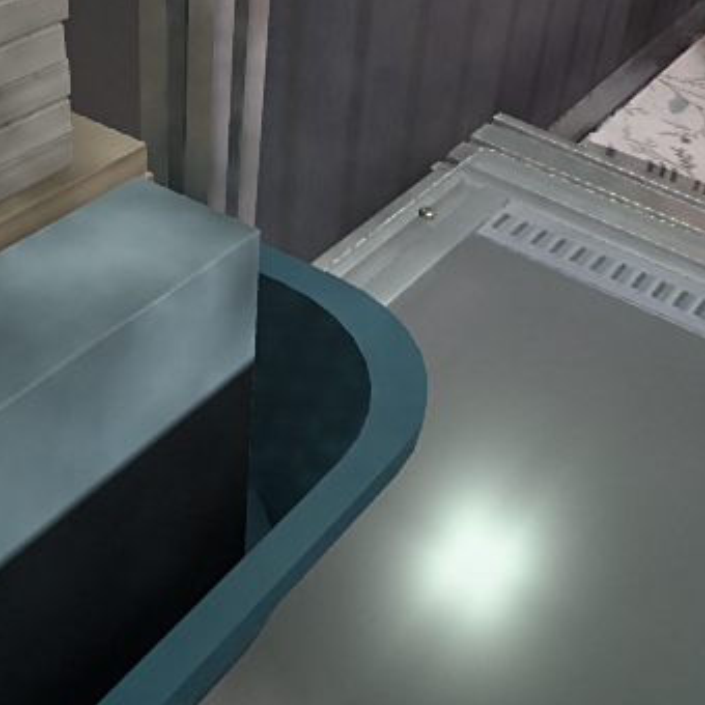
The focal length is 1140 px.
pixel (61, 61) or pixel (301, 63) in front: pixel (61, 61)
pixel (48, 631) or pixel (399, 339) in front: pixel (48, 631)
pixel (200, 529) or pixel (388, 9) in front: pixel (200, 529)
spatial distance pixel (61, 61) to pixel (48, 631) (m): 0.135
pixel (195, 538) distance to camera (m): 0.316
